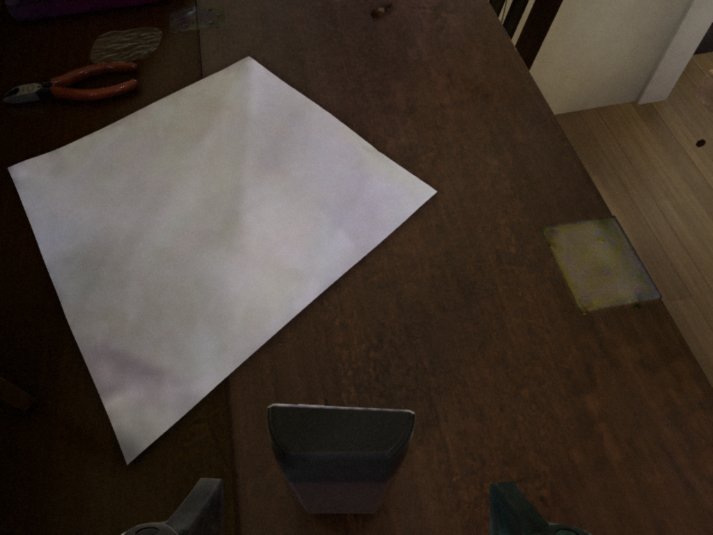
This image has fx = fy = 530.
The dark elongated block at 319,453 sits 19 centimetres from the camera.
The camera sees the white paper sheet at 158,239 at a depth of 43 centimetres.
The segment joining the red pliers at 48,89 and the dark elongated block at 319,453 has a length of 50 centimetres.
In the comparison between the surface at 397,172 and the surface at 111,24, the closer to the camera is the surface at 397,172.
The surface at 605,75 appears at a camera distance of 153 centimetres.
